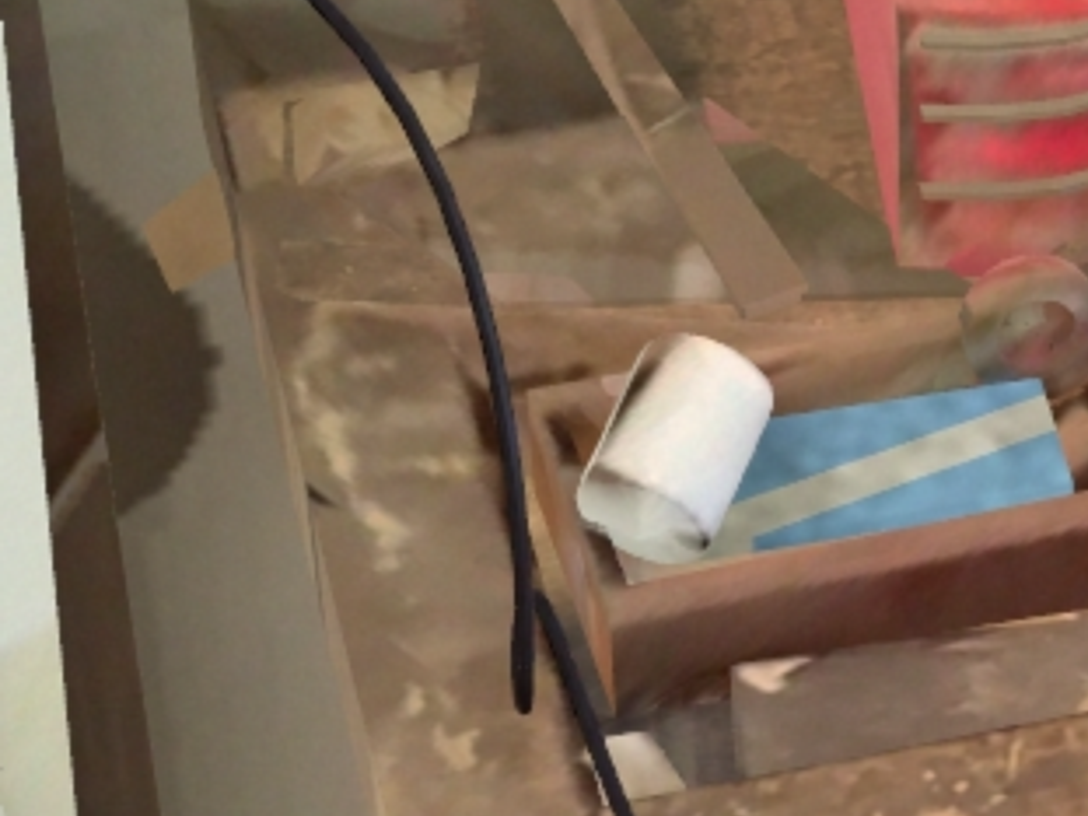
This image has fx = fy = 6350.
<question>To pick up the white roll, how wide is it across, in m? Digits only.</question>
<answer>0.05</answer>
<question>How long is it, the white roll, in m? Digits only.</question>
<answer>0.08</answer>
